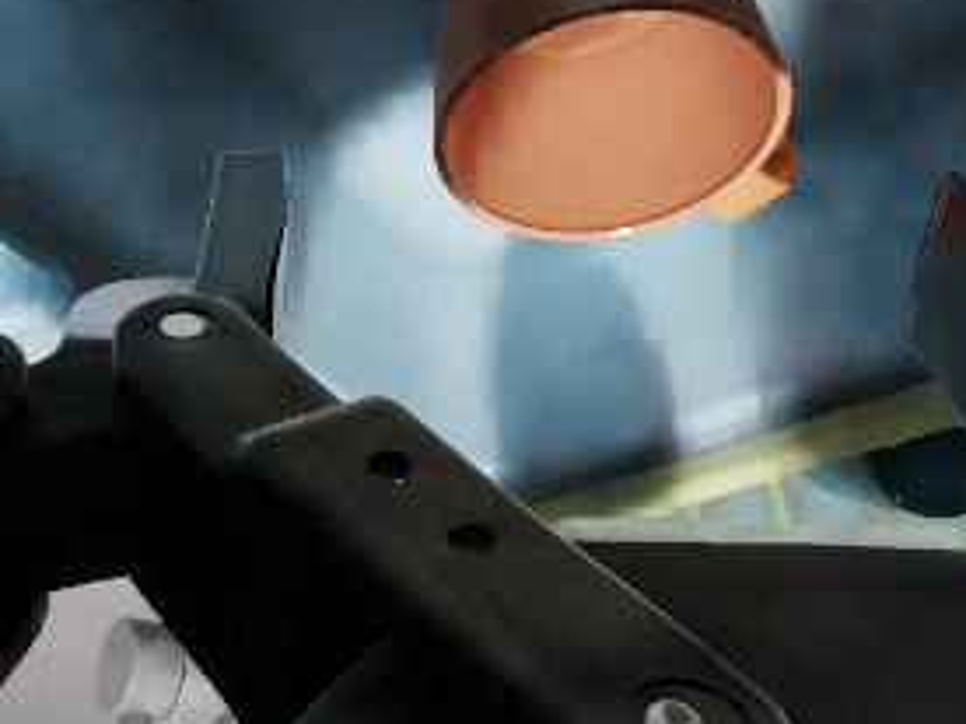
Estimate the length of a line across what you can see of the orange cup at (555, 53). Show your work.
True size ~ 5.3 cm
Edge pixels: (434, 64), (770, 34)
Size in pixels = sqrt((770 - 434)**2 + (64 - 34)**2) = 337 px
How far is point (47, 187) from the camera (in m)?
0.211
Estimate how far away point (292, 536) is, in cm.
9.7
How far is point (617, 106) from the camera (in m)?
0.267
